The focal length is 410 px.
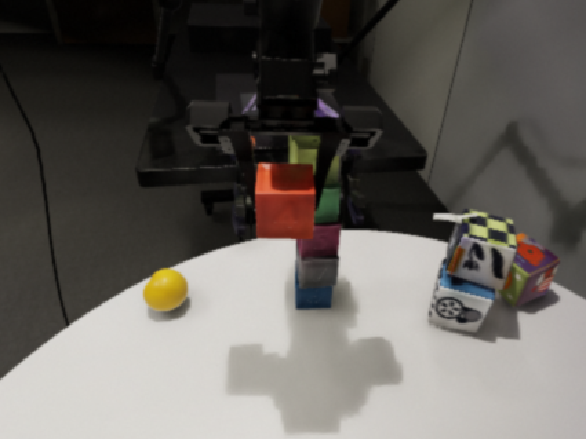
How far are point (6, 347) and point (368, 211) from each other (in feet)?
5.022

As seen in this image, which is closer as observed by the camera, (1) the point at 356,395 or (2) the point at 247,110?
(1) the point at 356,395

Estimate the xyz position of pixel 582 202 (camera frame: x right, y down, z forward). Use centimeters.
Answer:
(93.5, -5.4, 120.9)

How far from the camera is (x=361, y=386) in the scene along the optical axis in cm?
53.1

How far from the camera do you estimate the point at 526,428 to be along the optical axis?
48.1cm

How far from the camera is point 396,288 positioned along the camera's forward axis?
662 millimetres

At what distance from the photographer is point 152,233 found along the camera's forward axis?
1.951 meters

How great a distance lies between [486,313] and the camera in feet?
1.826

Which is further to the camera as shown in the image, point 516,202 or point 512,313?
point 516,202

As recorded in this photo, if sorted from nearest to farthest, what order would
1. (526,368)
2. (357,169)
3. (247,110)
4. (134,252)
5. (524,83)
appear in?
1. (526,368)
2. (357,169)
3. (247,110)
4. (524,83)
5. (134,252)

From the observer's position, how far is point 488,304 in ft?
1.787

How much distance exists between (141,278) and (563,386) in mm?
1534

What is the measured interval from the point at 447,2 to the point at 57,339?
2074 mm

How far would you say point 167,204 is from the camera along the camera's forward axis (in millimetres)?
2134

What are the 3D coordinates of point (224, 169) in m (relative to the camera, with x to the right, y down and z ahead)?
(-0.128, -0.099, 0.803)

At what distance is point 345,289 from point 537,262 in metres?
0.301

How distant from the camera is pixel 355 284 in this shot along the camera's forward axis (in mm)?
670

